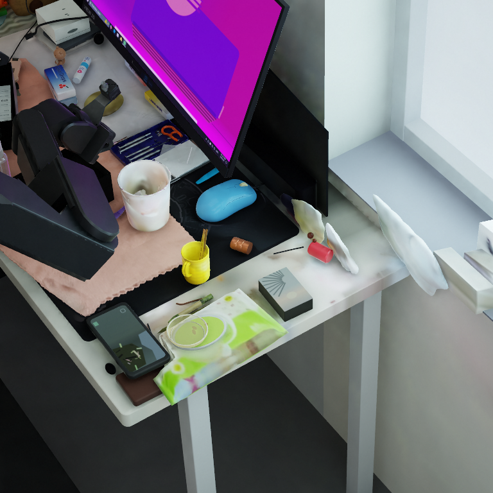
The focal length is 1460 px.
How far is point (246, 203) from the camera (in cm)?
261.5
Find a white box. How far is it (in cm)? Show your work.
Location: (77, 27)
Opposite edges: (47, 35), (89, 26)
Span in the image = sqrt((89 - 47)^2 + (35 - 26)^2) = 43 px
Actual span ≈ 8.7 cm
Distance = focal length * actual span / span in the image = 1460 * 8.7 / 43 = 295.4 cm
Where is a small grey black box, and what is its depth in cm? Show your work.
Location: (277, 285)
Opposite edges: (269, 274), (301, 313)
Span in the image = sqrt((301 - 269)^2 + (313 - 274)^2) = 50 px
Actual span ≈ 9.0 cm
Distance = focal length * actual span / span in the image = 1460 * 9.0 / 50 = 262.8 cm
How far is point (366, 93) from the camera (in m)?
2.61
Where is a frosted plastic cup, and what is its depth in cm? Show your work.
Location: (149, 201)
Opposite edges: (144, 160), (144, 231)
Span in the image = 231 - 160 = 71 px
Actual span ≈ 12.7 cm
Distance = focal length * actual span / span in the image = 1460 * 12.7 / 71 = 261.2 cm
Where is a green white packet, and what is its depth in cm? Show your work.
Location: (248, 324)
Opposite edges: (152, 378), (263, 310)
Span in the image = sqrt((263 - 152)^2 + (378 - 310)^2) = 130 px
Actual span ≈ 22.4 cm
Distance = focal length * actual span / span in the image = 1460 * 22.4 / 130 = 251.6 cm
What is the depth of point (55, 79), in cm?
284.4
